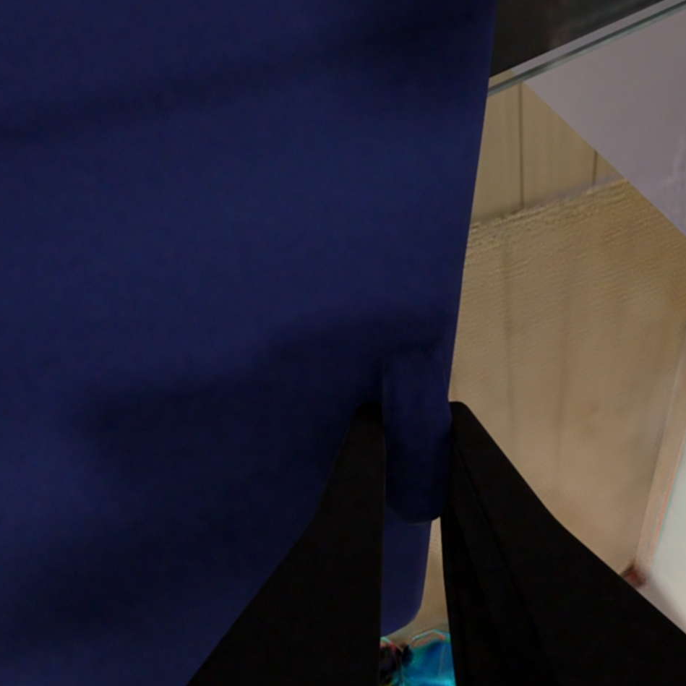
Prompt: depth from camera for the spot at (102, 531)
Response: approximately 11.5 centimetres

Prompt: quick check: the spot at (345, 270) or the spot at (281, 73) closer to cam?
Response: the spot at (281, 73)

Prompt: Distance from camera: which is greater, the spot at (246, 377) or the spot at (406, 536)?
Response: the spot at (406, 536)

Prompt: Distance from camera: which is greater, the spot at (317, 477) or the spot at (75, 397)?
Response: the spot at (317, 477)

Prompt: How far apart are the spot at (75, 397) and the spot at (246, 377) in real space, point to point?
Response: approximately 2.0 centimetres

